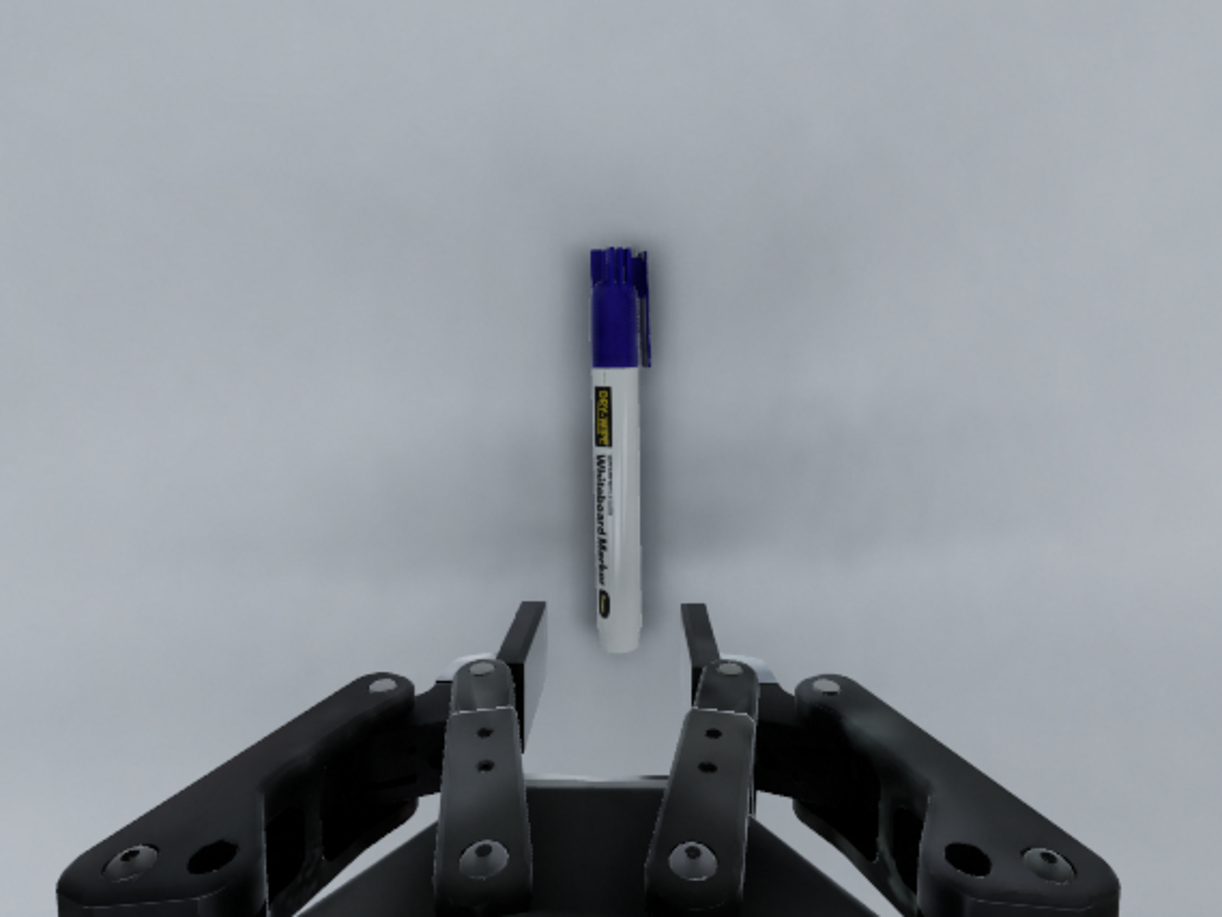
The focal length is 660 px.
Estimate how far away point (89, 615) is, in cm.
23.0
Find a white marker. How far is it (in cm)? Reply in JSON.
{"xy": [623, 598], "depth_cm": 21.5}
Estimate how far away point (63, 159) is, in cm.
21.8
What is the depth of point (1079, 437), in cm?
22.6
